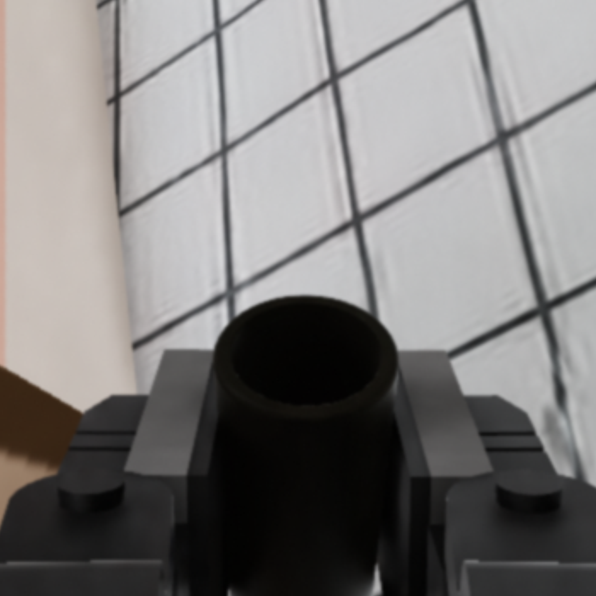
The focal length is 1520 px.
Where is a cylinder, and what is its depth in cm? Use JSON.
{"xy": [290, 409], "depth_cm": 12.5}
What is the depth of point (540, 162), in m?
0.32
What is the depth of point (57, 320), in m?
0.35
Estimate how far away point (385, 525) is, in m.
0.14
